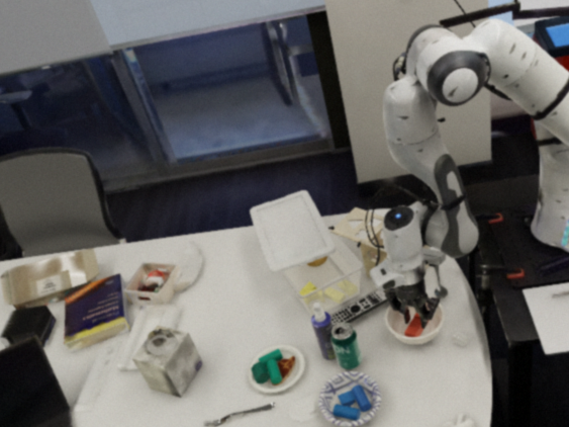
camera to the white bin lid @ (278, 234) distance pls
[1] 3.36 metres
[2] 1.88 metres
2
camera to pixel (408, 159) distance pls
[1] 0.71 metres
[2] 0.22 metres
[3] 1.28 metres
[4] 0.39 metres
3
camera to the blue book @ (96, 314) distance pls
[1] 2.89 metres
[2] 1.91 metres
2
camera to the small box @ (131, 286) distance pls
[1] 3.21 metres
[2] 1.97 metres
2
